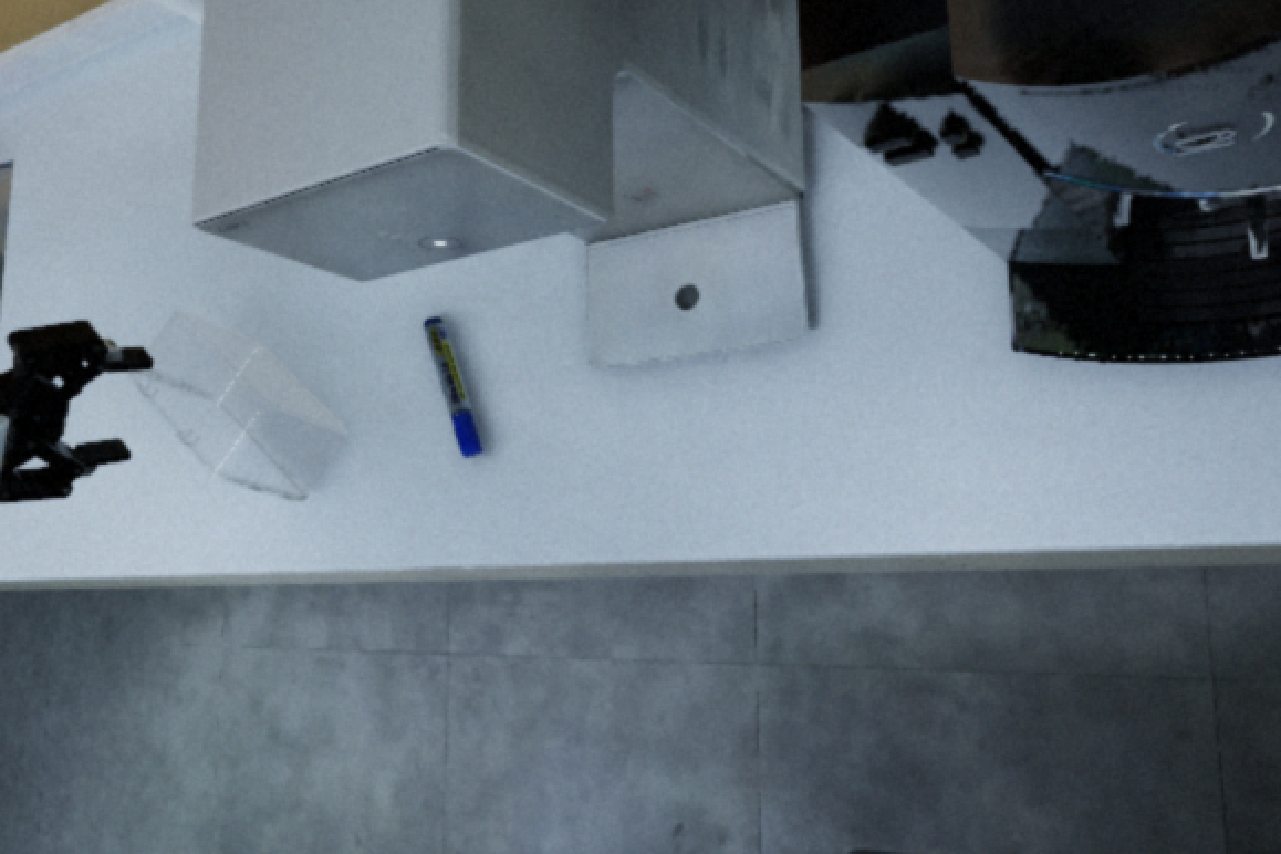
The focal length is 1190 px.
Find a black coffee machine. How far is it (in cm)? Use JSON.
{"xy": [1195, 40], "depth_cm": 38.6}
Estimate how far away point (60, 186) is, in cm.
139.6
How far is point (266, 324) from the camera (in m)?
1.153
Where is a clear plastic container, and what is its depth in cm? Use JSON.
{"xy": [193, 390], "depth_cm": 101.1}
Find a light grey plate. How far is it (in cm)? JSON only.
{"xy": [757, 271], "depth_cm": 82.9}
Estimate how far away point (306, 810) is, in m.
2.205
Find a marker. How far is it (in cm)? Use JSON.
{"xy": [439, 328], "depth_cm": 100.3}
